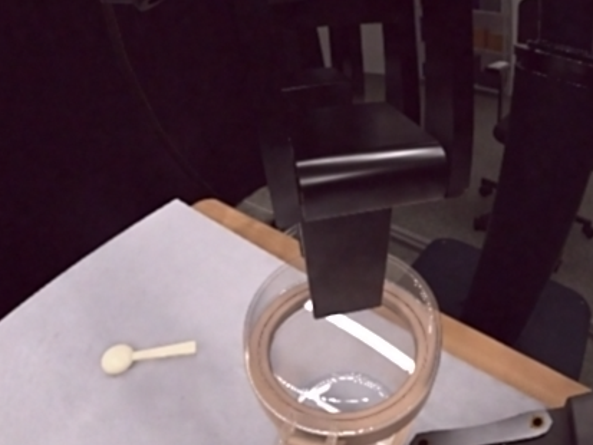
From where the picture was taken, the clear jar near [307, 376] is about 9.8 centimeters away.
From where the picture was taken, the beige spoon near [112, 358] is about 22.7 centimeters away.
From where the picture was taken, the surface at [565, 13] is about 26.9 centimeters away.
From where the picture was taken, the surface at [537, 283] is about 47.1 centimeters away.
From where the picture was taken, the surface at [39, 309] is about 29.4 centimeters away.
